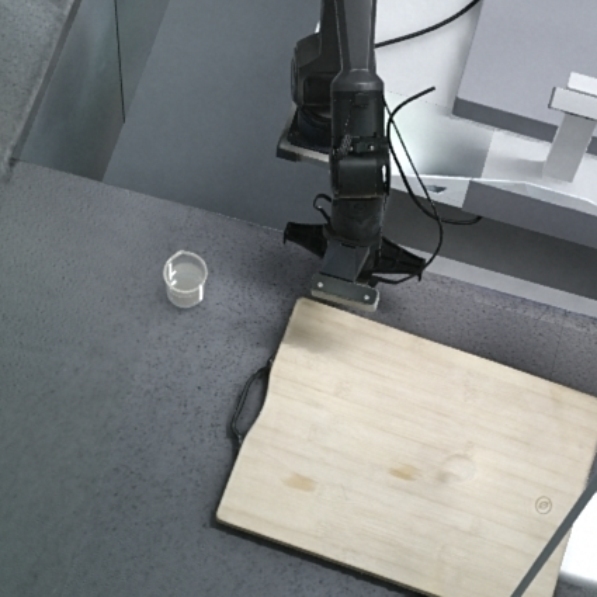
Query: How far should the jaws open to grab the clear beaker in m? Use a full sentence.
Result: The clear beaker is approximately 0.05 metres in width.
Query: I'd like the distance from the camera to the wooden cutting board. In m, please. Use a full sentence.
Result: The camera sees the wooden cutting board at a depth of 2.23 metres.
